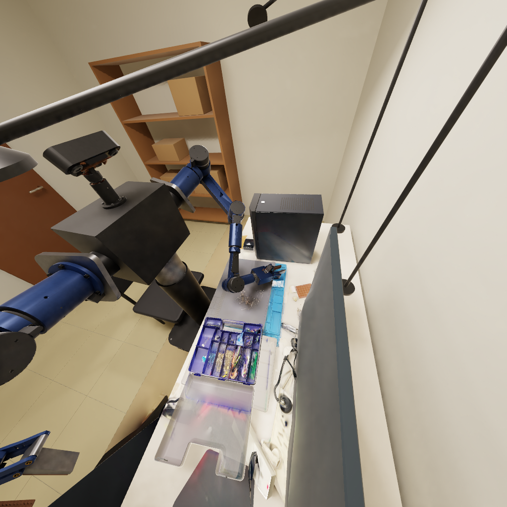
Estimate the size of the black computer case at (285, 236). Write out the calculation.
True size ≈ 38.9 cm
Opposite edges: (285, 261), (286, 194)
Apparent size = √((286 - 285)² + (261 - 194)²) = 67 px
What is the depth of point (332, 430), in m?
0.238
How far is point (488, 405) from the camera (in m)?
0.311
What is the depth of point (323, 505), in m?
0.236
